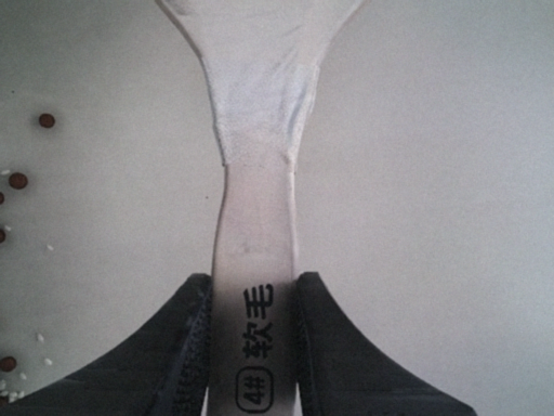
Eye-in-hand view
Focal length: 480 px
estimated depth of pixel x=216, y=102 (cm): 13
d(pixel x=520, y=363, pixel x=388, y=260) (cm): 8
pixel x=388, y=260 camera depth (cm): 23
